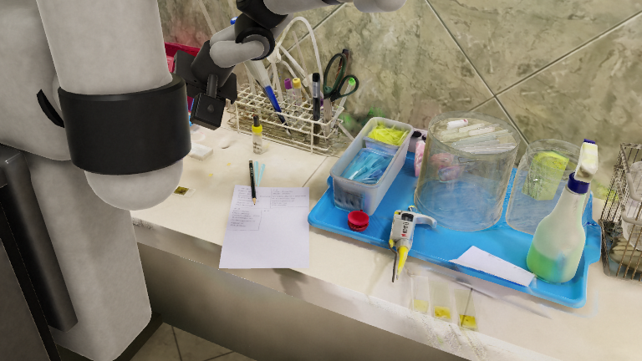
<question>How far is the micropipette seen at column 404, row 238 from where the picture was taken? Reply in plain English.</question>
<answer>The depth is 80.2 centimeters.</answer>
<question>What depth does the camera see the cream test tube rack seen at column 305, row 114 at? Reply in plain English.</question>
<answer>111.0 centimeters from the camera.</answer>
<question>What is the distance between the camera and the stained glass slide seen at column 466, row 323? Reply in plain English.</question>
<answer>Somewhere near 72.3 centimeters.</answer>
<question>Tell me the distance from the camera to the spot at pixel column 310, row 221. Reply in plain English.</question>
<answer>86.3 centimeters or so.</answer>
